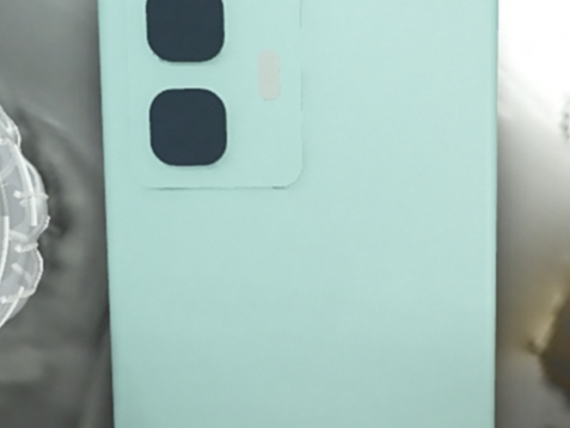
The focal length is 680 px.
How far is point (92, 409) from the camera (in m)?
0.14
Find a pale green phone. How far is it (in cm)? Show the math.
Position in the image: (286, 321)
Edge pixels: (109, 292), (495, 292)
Size in the image = 495 − 109 = 386 px
Physical size ≈ 7.4 cm
Depth = focal length × physical size / size in the image = 680 × 7.4 / 386 = 13.0 cm
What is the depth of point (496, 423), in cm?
14.3
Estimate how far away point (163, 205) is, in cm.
12.9
